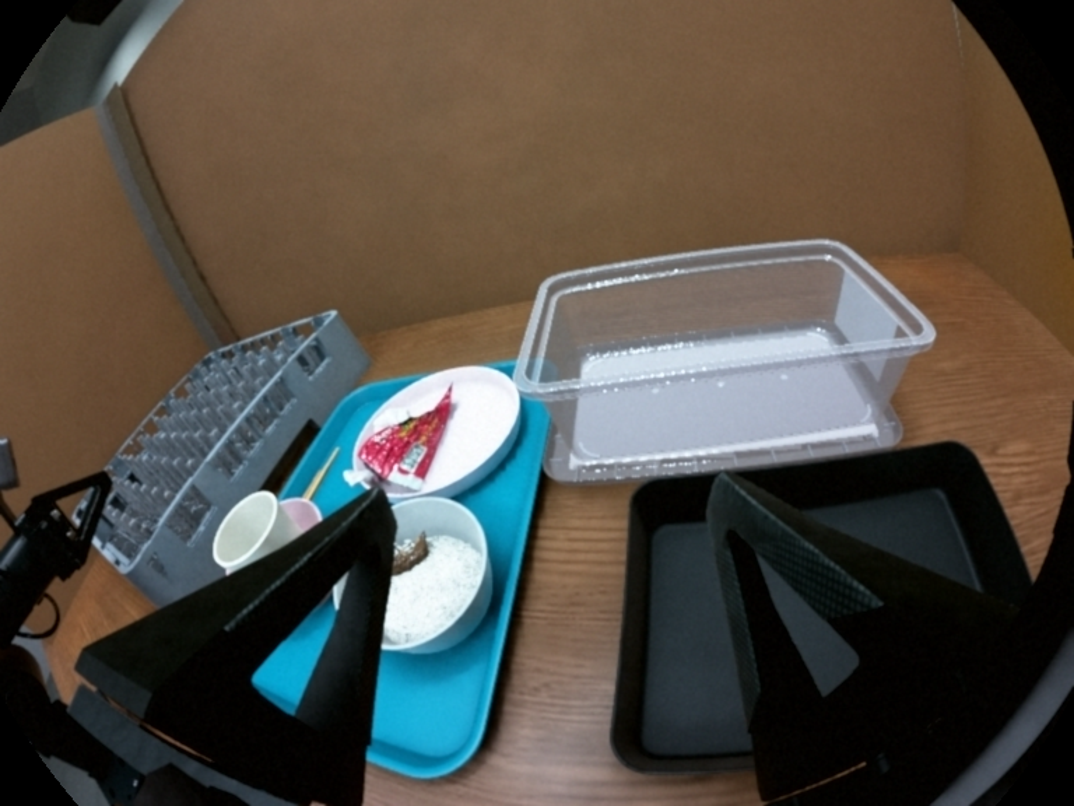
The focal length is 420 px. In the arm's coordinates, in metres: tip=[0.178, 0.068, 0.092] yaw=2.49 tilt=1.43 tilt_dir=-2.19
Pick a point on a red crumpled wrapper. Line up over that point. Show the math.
Red crumpled wrapper: pixel (411, 462)
Spot straight below the gripper: (626, 674)
Error right in the image: about -0.168 m
Error up in the image: about 0.197 m
Image right, in the arm's axes = (cos(yaw), sin(yaw)) = (cos(2.49), sin(2.49)) = (-0.795, 0.606)
Image up, in the arm's axes = (-sin(yaw), cos(yaw)) = (-0.606, -0.795)
Move = error right * image right + error up * image up = -0.168 * (-0.795, 0.606) + 0.197 * (-0.606, -0.795) = (0.014, -0.258) m
Goal = tip + move = (0.178, 0.068) + (0.014, -0.258) = (0.192, -0.190) m
Distance to move = sqrt(0.014^2 + (-0.258)^2) = 0.258 m
Lined up already (within 0.02 m)? 0.258 >= 0.02, so no
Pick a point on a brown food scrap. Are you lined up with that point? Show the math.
Brown food scrap: pixel (406, 563)
Spot straight below the gripper: (626, 674)
Error right in the image: about -0.138 m
Error up in the image: about 0.077 m
Image right, in the arm's axes = (cos(yaw), sin(yaw)) = (cos(2.49), sin(2.49)) = (-0.795, 0.606)
Image up, in the arm's axes = (-sin(yaw), cos(yaw)) = (-0.606, -0.795)
Move = error right * image right + error up * image up = -0.138 * (-0.795, 0.606) + 0.077 * (-0.606, -0.795) = (0.063, -0.145) m
Goal = tip + move = (0.178, 0.068) + (0.063, -0.145) = (0.241, -0.077) m
Distance to move = sqrt(0.063^2 + (-0.145)^2) = 0.158 m
Lined up (within 0.02 m)? 0.158 >= 0.02, so no
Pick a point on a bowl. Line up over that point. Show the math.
Bowl: pixel (441, 521)
Spot straight below the gripper: (626, 674)
Error right in the image: about -0.120 m
Error up in the image: about 0.118 m
Image right, in the arm's axes = (cos(yaw), sin(yaw)) = (cos(2.49), sin(2.49)) = (-0.795, 0.606)
Image up, in the arm's axes = (-sin(yaw), cos(yaw)) = (-0.606, -0.795)
Move = error right * image right + error up * image up = -0.120 * (-0.795, 0.606) + 0.118 * (-0.606, -0.795) = (0.024, -0.167) m
Goal = tip + move = (0.178, 0.068) + (0.024, -0.167) = (0.202, -0.099) m
Distance to move = sqrt(0.024^2 + (-0.167)^2) = 0.169 m
Lined up already (within 0.02 m)? 0.169 >= 0.02, so no
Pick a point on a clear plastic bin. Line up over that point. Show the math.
Clear plastic bin: pixel (643, 323)
Spot straight below the gripper: (626, 674)
Error right in the image: about 0.073 m
Error up in the image: about 0.312 m
Image right, in the arm's axes = (cos(yaw), sin(yaw)) = (cos(2.49), sin(2.49)) = (-0.795, 0.606)
Image up, in the arm's axes = (-sin(yaw), cos(yaw)) = (-0.606, -0.795)
Move = error right * image right + error up * image up = 0.073 * (-0.795, 0.606) + 0.312 * (-0.606, -0.795) = (-0.247, -0.204) m
Goal = tip + move = (0.178, 0.068) + (-0.247, -0.204) = (-0.069, -0.136) m
Distance to move = sqrt((-0.247)^2 + (-0.204)^2) = 0.320 m
Lined up already (within 0.02 m)? 0.320 >= 0.02, so no
